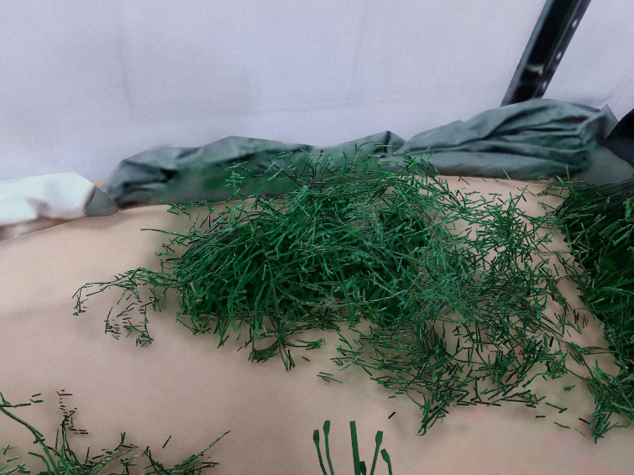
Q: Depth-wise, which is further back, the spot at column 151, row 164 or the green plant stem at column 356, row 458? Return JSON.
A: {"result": "spot at column 151, row 164"}
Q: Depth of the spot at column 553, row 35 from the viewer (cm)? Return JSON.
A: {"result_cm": 67.0}
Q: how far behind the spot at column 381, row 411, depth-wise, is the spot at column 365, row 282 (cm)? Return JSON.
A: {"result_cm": 8.7}
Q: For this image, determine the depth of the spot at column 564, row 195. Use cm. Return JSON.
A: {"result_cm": 67.3}
